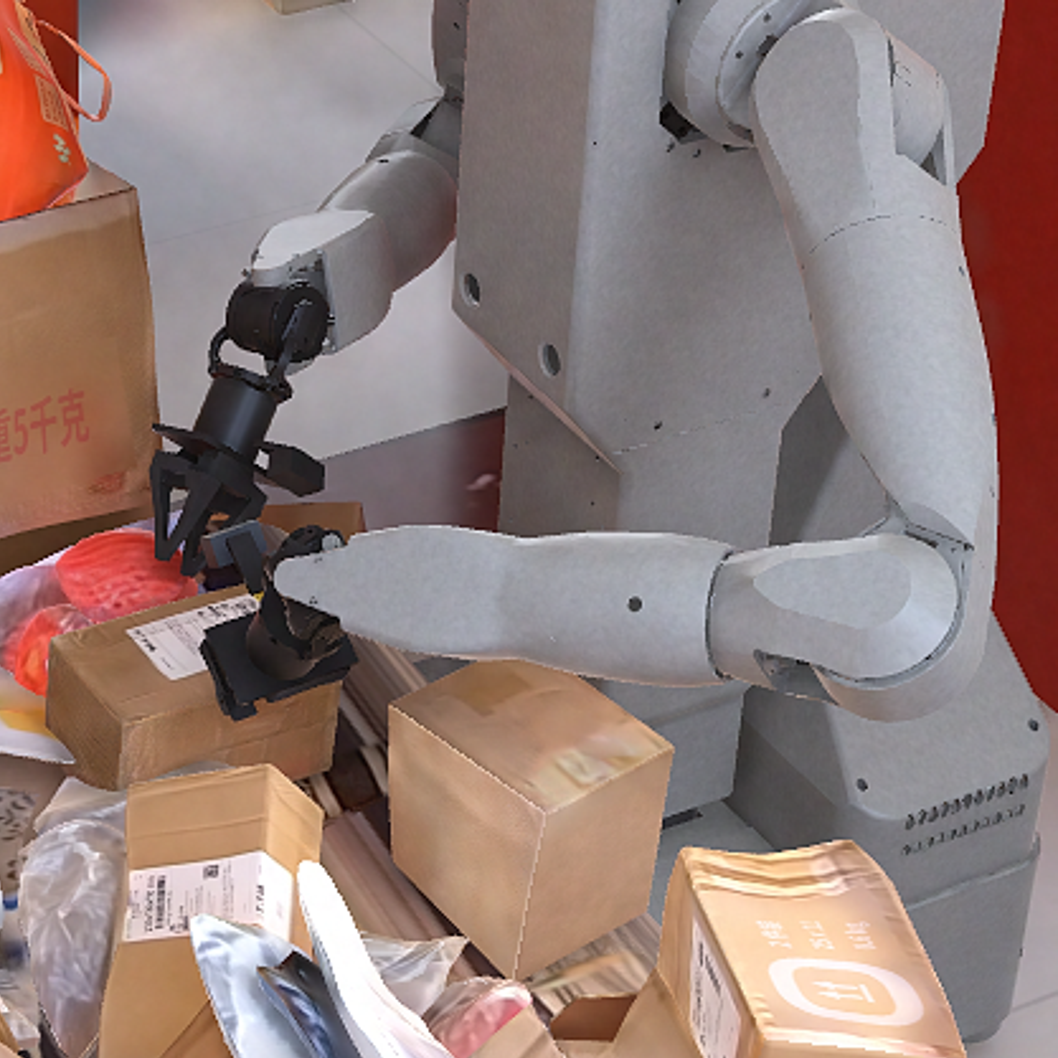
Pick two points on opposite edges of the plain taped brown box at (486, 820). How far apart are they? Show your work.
True span ≈ 21.2 cm
Edge pixels: (391, 820), (661, 820)
Span in pixels = 661 − 391 = 270 px
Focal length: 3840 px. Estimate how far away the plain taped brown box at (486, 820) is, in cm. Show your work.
Depth = focal length × true span / span in pixels = 3840 × 21.2 / 270 = 301.5 cm
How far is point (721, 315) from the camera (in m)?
3.02
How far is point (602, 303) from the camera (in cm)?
294.6
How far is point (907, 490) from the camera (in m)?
2.58
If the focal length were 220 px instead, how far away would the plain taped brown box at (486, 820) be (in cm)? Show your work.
Depth = focal length × true span / span in pixels = 220 × 21.2 / 270 = 17.3 cm
